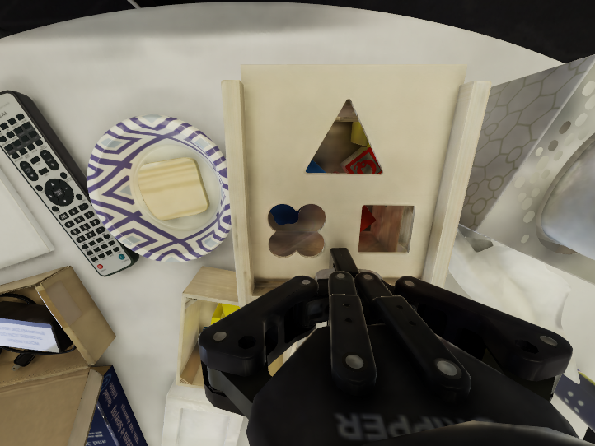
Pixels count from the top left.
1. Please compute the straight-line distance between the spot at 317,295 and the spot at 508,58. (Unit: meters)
0.31 m
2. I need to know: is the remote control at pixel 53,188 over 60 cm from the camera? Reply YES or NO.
NO
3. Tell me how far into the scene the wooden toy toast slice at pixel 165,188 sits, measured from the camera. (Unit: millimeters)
272 mm
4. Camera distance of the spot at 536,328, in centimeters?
9 cm
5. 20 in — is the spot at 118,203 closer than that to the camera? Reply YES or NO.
YES
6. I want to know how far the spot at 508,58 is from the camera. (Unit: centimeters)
25 cm
